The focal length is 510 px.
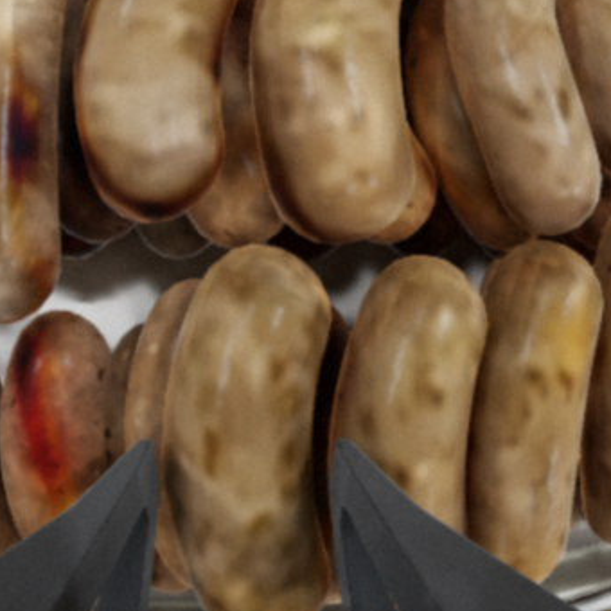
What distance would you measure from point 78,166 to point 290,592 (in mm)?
116

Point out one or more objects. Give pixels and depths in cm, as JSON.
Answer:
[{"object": "sausage", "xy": [218, 527], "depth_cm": 9.7}]

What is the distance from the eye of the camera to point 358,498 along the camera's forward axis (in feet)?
0.279

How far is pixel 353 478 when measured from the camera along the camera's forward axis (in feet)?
0.291

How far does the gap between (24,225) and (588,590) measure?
23.4 centimetres

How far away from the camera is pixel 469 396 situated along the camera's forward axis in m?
0.113

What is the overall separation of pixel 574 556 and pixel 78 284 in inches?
9.34

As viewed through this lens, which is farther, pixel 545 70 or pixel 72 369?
pixel 72 369

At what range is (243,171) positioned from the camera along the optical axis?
0.124 m

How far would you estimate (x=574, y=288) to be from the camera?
0.111 metres

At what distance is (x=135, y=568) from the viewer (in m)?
0.086

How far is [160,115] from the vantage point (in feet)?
0.332

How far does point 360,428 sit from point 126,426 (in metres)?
0.067

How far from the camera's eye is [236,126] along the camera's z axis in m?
0.125

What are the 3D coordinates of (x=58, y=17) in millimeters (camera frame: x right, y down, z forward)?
(-59, -73, 102)

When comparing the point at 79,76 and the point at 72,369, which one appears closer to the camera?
the point at 79,76

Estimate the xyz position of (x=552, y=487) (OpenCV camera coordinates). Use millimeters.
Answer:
(61, 43, 109)
